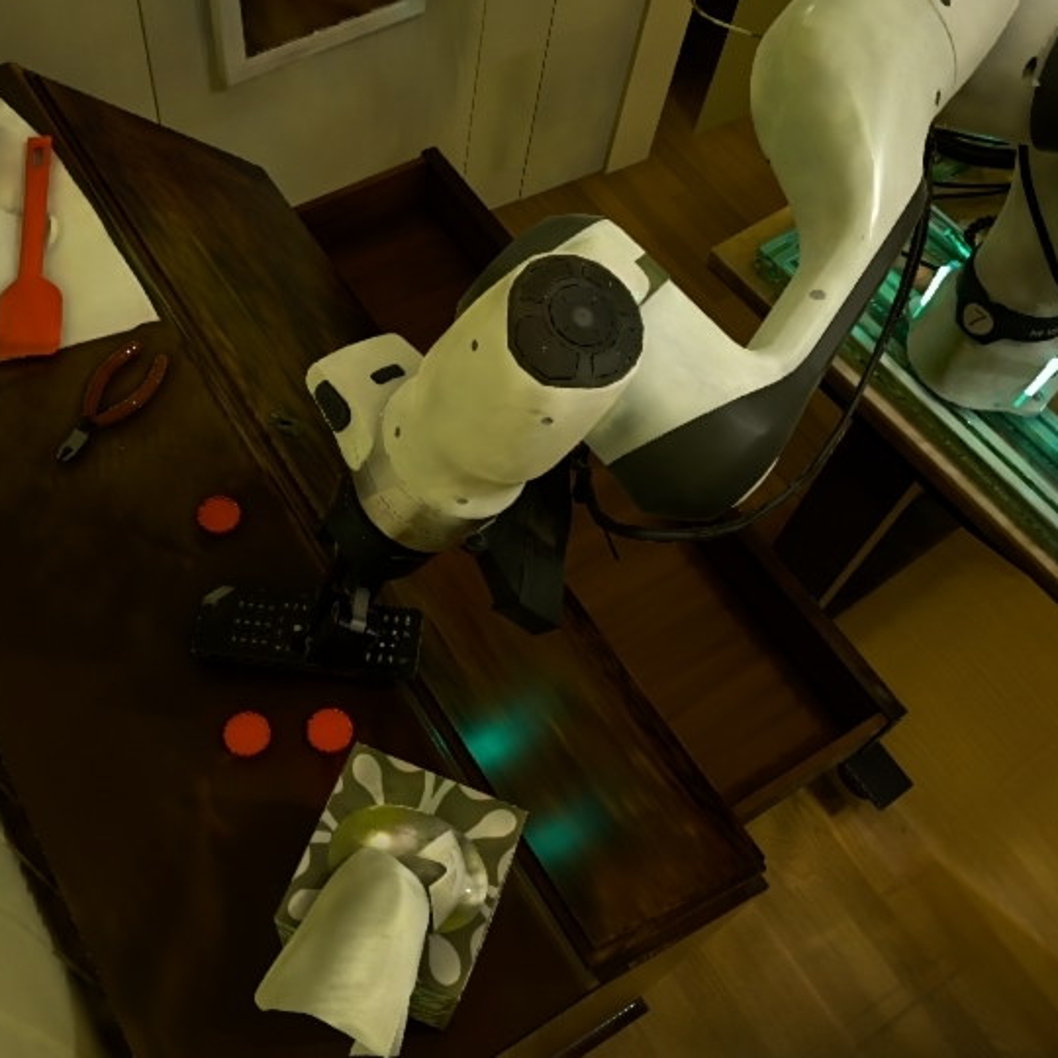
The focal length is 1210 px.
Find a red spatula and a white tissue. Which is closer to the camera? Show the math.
Red spatula: pixel (22, 326), depth: about 101.9 cm
White tissue: pixel (361, 968), depth: about 60.2 cm
Compare the depths: 60.2 < 101.9
Answer: white tissue
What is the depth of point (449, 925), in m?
0.673
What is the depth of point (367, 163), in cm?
225.7
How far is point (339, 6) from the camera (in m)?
1.888
